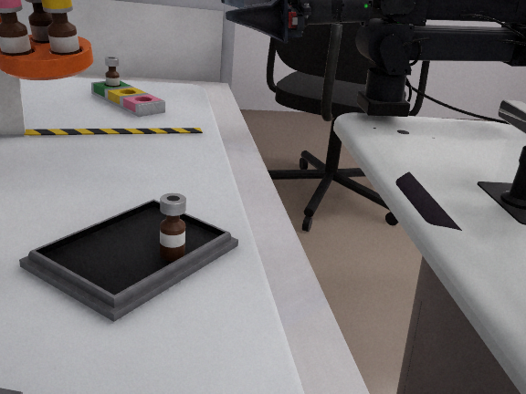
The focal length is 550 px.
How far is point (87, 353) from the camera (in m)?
0.29
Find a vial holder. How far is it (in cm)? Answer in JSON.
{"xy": [145, 103], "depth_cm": 62.2}
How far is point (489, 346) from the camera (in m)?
0.43
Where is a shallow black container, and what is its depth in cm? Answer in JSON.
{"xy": [125, 255], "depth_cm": 35.8}
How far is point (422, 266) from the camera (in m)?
0.87
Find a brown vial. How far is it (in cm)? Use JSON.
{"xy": [61, 42], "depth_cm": 32.5}
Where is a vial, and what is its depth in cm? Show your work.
Pixel: (112, 74)
Endpoints: (112, 56), (112, 86)
Apparent span = 86 - 56 = 30 px
True span ≈ 3.5 cm
Distance = focal length · true span / apparent span = 550 · 3.5 / 30 = 64.2 cm
